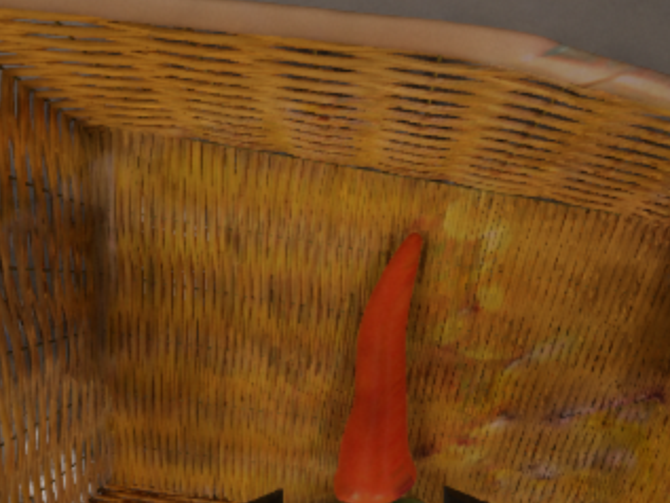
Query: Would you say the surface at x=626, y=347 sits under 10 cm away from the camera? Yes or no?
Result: no
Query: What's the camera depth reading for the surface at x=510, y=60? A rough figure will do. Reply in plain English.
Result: The surface at x=510, y=60 sits 15 cm from the camera.
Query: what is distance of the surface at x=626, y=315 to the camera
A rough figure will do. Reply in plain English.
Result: The camera is separated from the surface at x=626, y=315 by 21 cm.
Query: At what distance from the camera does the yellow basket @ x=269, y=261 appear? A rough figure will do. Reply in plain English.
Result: Seen from the camera, the yellow basket @ x=269, y=261 lies at a depth of 23 cm.
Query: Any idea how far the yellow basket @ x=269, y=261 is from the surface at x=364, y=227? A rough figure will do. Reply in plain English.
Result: The Euclidean distance from the yellow basket @ x=269, y=261 to the surface at x=364, y=227 measures 6 cm.
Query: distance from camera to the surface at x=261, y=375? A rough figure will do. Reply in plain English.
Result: The surface at x=261, y=375 sits 24 cm from the camera.
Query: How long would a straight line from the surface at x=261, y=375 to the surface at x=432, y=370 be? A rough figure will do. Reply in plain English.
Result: Going straight from the surface at x=261, y=375 to the surface at x=432, y=370 covers 10 cm.
